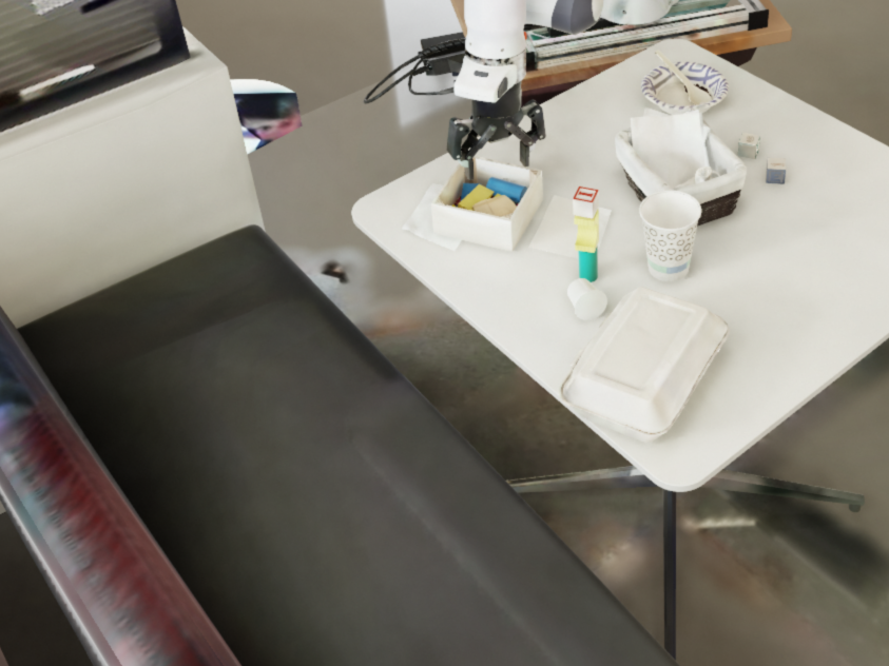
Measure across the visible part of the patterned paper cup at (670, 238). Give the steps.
Actual span ≈ 13.6 cm
Opposite edges: (670, 189), (670, 281)
Span in the image = 281 - 189 = 92 px
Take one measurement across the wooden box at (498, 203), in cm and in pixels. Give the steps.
Actual span ≈ 15.2 cm
Opposite edges: (440, 190), (534, 212)
Span in the image = √((534 - 440)² + (212 - 190)²) = 97 px
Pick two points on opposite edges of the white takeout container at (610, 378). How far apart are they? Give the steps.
Actual span ≈ 15.2 cm
Opposite edges: (596, 333), (692, 392)
Span in the image = √((692 - 596)² + (392 - 333)²) = 113 px
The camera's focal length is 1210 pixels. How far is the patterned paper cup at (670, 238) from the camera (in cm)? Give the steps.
Depth = focal length × actual span / span in the image = 1210 × 13.6 / 92 = 178.9 cm
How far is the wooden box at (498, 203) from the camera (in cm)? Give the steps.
Depth = focal length × actual span / span in the image = 1210 × 15.2 / 97 = 189.6 cm
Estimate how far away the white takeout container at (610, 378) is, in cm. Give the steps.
Depth = focal length × actual span / span in the image = 1210 × 15.2 / 113 = 162.8 cm
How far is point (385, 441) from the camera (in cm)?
191.9
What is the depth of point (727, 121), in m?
2.10
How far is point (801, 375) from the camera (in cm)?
163.9
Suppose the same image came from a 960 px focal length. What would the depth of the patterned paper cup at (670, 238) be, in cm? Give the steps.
Depth = focal length × actual span / span in the image = 960 × 13.6 / 92 = 141.9 cm
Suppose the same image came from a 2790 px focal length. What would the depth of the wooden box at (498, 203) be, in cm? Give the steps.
Depth = focal length × actual span / span in the image = 2790 × 15.2 / 97 = 437.2 cm
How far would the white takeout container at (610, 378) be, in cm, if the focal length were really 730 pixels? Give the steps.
Depth = focal length × actual span / span in the image = 730 × 15.2 / 113 = 98.2 cm
